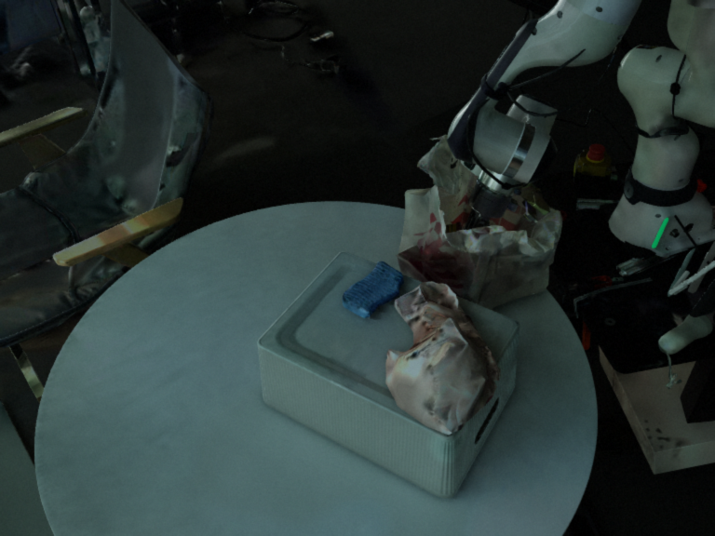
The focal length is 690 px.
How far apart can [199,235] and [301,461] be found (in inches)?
25.07

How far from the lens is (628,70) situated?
4.120ft

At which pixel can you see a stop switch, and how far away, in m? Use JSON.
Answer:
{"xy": [595, 170], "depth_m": 1.614}

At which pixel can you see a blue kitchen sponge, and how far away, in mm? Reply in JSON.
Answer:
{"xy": [382, 279], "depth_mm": 1199}

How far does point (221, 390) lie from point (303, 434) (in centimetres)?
18.2

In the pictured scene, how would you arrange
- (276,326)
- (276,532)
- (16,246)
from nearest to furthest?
1. (276,532)
2. (276,326)
3. (16,246)

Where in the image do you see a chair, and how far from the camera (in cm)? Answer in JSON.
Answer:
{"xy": [128, 158], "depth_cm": 223.4}

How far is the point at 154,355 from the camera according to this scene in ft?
4.324

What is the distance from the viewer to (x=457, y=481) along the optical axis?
3.546 ft

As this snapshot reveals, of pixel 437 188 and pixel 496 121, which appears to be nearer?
pixel 496 121

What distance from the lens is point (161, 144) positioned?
6.787ft

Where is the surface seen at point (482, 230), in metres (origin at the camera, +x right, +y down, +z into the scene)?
(0.229, -0.069, 1.260)

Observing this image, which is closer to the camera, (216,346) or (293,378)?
(293,378)

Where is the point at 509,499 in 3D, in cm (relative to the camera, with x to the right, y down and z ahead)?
(24.0, 36.4, 108.3)

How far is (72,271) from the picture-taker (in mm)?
2096

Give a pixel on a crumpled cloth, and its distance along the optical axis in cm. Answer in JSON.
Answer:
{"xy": [462, 376], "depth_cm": 98.7}

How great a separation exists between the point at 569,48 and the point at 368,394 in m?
0.598

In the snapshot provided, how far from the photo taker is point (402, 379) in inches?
40.00

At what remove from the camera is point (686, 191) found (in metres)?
1.341

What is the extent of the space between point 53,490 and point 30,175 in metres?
1.479

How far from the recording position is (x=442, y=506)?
3.536 feet
